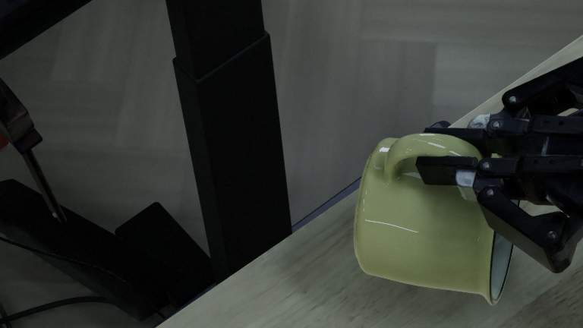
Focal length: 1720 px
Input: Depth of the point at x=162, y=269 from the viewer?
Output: 1.89 m.
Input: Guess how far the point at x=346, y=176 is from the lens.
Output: 1.99 m.
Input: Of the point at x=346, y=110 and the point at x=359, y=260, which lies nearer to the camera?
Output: The point at x=359, y=260.
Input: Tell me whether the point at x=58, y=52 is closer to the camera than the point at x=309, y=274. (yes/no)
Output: No.
